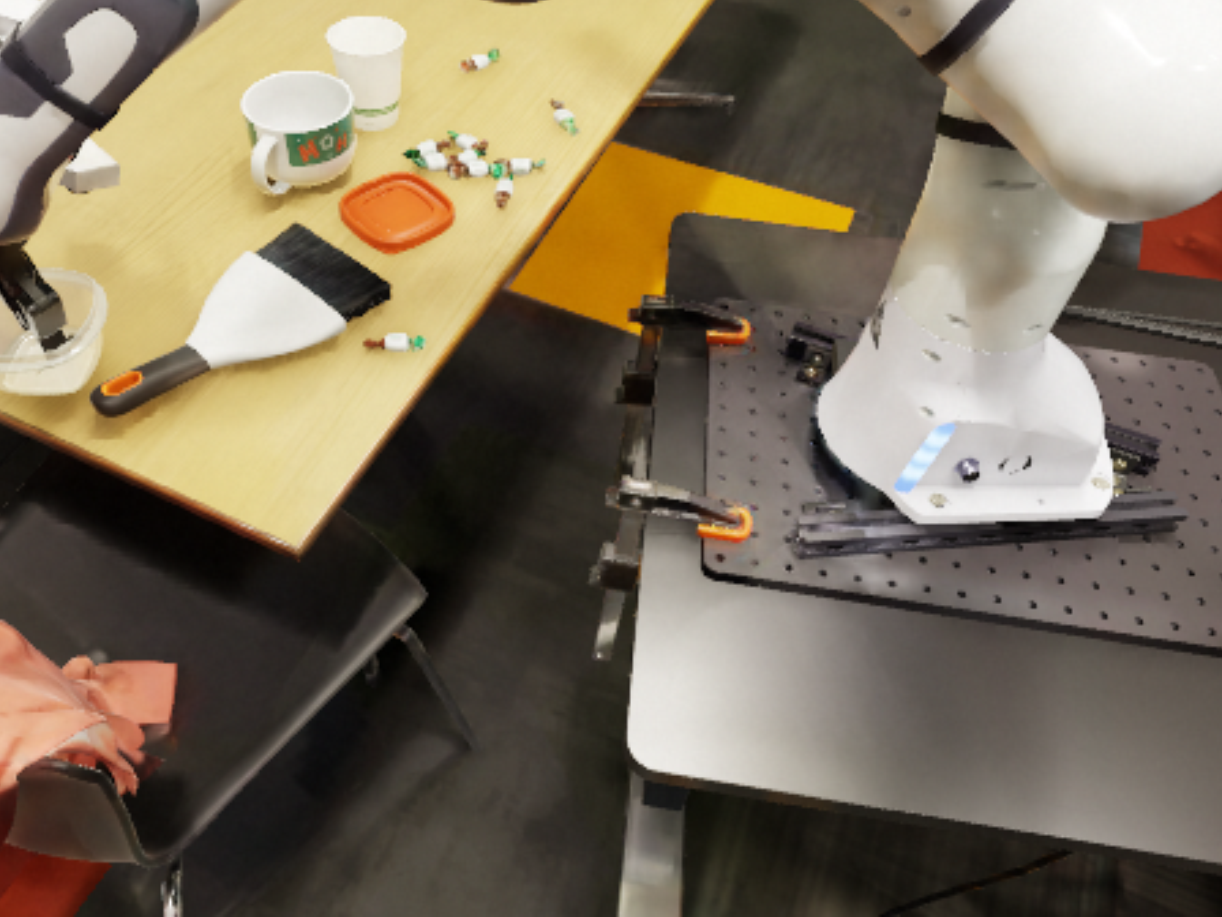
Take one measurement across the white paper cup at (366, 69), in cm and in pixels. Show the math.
Real size ≈ 13.1 cm
Edges: (366, 16), (366, 130)
Size in the image = 130 - 16 = 114 px
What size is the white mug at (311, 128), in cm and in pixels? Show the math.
Real size ≈ 11.4 cm
Edges: (248, 138), (354, 122)
Size in the image = √((354 - 248)² + (138 - 122)²) = 107 px
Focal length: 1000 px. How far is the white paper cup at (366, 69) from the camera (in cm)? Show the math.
Distance = focal length · real size / size in the image = 1000 · 13.1 / 114 = 114.9 cm
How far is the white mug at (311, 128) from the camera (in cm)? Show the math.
Distance = focal length · real size / size in the image = 1000 · 11.4 / 107 = 106.5 cm
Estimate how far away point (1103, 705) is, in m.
0.692
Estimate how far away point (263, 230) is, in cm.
107.4
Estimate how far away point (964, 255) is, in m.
0.618
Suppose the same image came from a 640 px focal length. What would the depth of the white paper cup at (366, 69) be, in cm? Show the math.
Distance = focal length · real size / size in the image = 640 · 13.1 / 114 = 73.5 cm
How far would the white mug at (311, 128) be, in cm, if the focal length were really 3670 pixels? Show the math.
Distance = focal length · real size / size in the image = 3670 · 11.4 / 107 = 391.0 cm
